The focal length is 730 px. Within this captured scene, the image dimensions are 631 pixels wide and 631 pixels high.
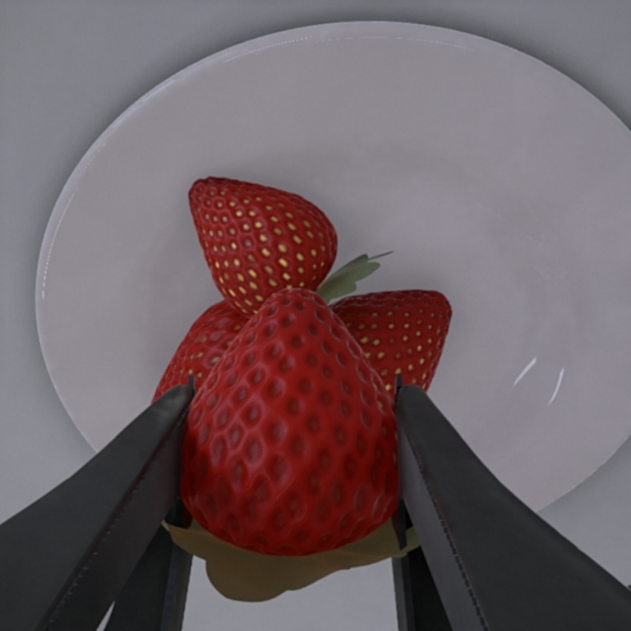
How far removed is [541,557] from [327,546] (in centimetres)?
3.7

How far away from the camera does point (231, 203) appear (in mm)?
150

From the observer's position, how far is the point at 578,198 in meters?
0.16

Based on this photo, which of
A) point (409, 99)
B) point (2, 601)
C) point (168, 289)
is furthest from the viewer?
point (168, 289)

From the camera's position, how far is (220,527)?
0.320 ft

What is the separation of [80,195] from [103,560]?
10.2 cm

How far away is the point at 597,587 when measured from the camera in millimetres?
64

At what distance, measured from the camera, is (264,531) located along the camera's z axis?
0.09 m

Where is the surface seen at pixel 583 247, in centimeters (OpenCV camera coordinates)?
(6.1, -1.5, 16.5)

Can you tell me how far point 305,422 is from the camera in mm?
95

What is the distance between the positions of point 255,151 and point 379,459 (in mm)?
79

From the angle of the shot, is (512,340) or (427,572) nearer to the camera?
(427,572)

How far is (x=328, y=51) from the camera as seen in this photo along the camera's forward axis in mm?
138

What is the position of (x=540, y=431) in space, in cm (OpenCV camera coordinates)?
(6.1, 3.2, 19.8)

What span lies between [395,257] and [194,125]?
0.188 feet

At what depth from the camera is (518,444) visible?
7.91 inches

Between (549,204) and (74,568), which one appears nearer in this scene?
(74,568)
